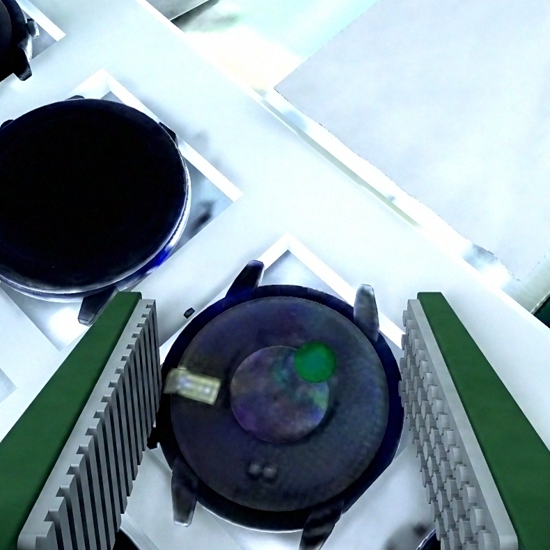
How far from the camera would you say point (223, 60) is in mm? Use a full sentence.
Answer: Measured from the camera, point (223, 60) is 246 millimeters away.
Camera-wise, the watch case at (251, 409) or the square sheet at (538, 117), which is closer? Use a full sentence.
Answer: Of the watch case at (251, 409) and the square sheet at (538, 117), the shallower in depth is the watch case.
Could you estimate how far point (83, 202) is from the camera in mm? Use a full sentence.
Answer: Relative to the camera, point (83, 202) sits at a depth of 159 millimeters.
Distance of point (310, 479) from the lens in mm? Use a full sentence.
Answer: In this image, the depth of point (310, 479) is roughly 134 millimeters.
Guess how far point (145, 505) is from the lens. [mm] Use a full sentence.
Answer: The distance between the lens and point (145, 505) is 136 millimeters.
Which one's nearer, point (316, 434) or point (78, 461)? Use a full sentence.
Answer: Of point (78, 461) and point (316, 434), the one nearer the lens is point (78, 461).
